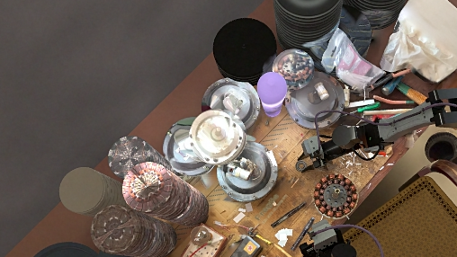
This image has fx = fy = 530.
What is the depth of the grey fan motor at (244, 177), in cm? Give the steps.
Physical size ≈ 18.4 cm
Edges: (226, 193), (273, 154)
Apparent size = √((273 - 226)² + (193 - 154)²) = 61 px
Depth = focal length · physical size / apparent size = 530 · 18.4 / 61 = 159.9 cm
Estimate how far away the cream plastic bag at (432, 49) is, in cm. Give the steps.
Physical size ≈ 23.9 cm
Edges: (397, 20), (455, 69)
Apparent size = √((455 - 397)² + (69 - 20)²) = 76 px
Depth = focal length · physical size / apparent size = 530 · 23.9 / 76 = 166.7 cm
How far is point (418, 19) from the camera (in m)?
1.61
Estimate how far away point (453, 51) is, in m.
1.64
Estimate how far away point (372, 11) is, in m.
1.60
